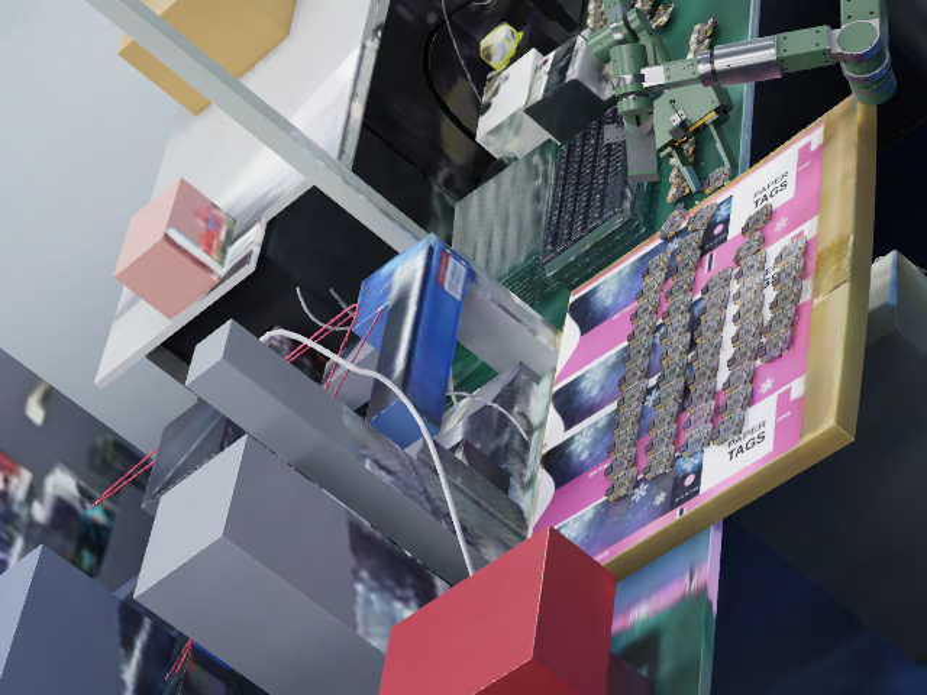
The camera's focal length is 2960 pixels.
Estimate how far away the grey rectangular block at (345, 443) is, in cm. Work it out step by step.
Actual span ≈ 11.6 cm
Endpoints: (316, 483), (363, 420)
Apparent span = √((363 - 316)² + (483 - 420)²) = 79 px
Depth = focal length × actual span / apparent span = 2960 × 11.6 / 79 = 434.6 cm
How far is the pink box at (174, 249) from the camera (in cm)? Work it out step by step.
Actual span ≈ 20.2 cm
Endpoints: (138, 296), (212, 201)
Apparent span = √((212 - 138)² + (296 - 201)²) = 120 px
Depth = focal length × actual span / apparent span = 2960 × 20.2 / 120 = 498.3 cm
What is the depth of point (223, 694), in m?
4.409
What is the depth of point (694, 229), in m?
4.568
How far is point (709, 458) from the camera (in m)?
4.119
